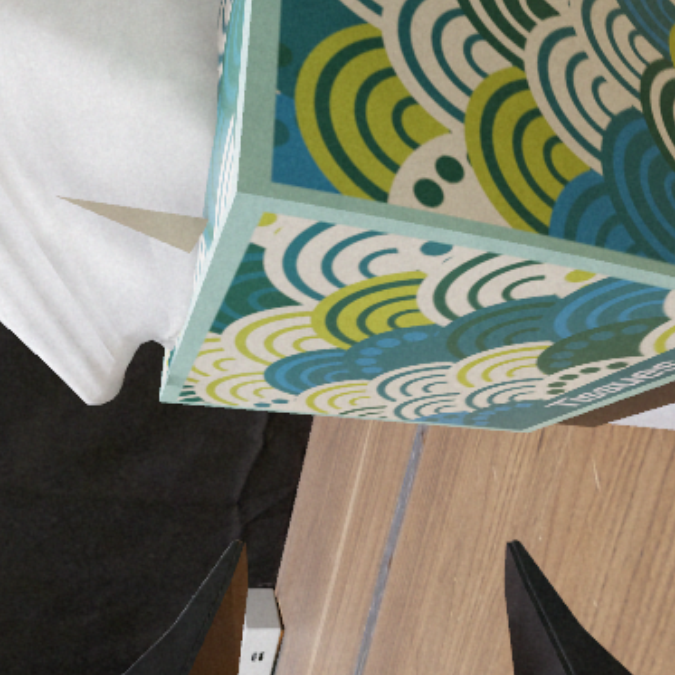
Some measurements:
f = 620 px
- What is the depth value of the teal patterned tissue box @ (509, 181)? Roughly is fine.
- 10 cm
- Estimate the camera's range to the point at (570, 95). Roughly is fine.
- 11 cm
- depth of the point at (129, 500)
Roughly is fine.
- 72 cm
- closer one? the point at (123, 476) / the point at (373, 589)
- the point at (373, 589)
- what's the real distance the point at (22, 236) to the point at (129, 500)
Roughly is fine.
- 65 cm
